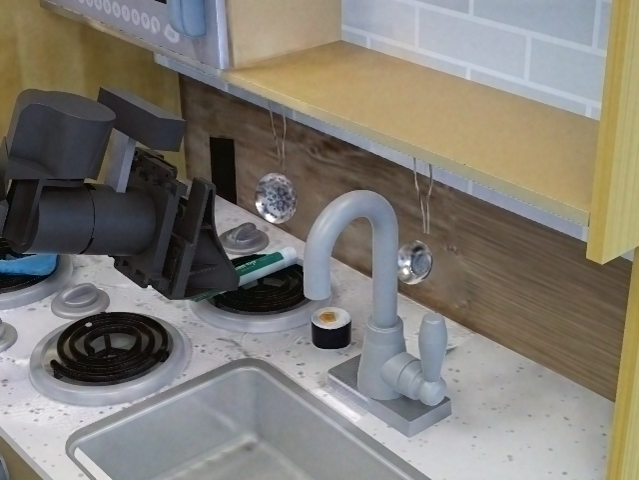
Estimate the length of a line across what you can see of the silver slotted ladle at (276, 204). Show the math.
Physical span ~ 4.9 cm
Edge pixels: (276, 173), (276, 223)
Apparent span = 223 - 173 = 50 px
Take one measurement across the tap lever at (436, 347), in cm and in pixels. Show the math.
Physical span ~ 2.1 cm
Edge pixels: (418, 347), (447, 347)
Apparent span = 447 - 418 = 29 px
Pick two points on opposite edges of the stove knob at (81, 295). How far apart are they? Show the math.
Physical span ~ 3.6 cm
Edge pixels: (60, 301), (97, 291)
Apparent span = sqrt((97 - 60)**2 + (301 - 291)**2) = 38 px
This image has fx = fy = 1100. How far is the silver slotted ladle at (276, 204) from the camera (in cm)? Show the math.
Depth = focal length * physical span / apparent span = 1100 * 4.9 / 50 = 107.8 cm
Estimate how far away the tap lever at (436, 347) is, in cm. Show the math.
Depth = focal length * physical span / apparent span = 1100 * 2.1 / 29 = 79.7 cm
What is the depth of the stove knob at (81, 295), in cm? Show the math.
Depth = focal length * physical span / apparent span = 1100 * 3.6 / 38 = 104.2 cm
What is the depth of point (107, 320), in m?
0.972
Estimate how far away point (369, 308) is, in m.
1.020
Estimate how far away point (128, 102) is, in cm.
85.7
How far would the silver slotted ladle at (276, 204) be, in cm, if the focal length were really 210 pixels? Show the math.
Depth = focal length * physical span / apparent span = 210 * 4.9 / 50 = 20.6 cm
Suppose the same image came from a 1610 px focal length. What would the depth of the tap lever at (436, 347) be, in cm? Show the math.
Depth = focal length * physical span / apparent span = 1610 * 2.1 / 29 = 116.6 cm
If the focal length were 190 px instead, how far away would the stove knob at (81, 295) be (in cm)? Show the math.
Depth = focal length * physical span / apparent span = 190 * 3.6 / 38 = 18.0 cm
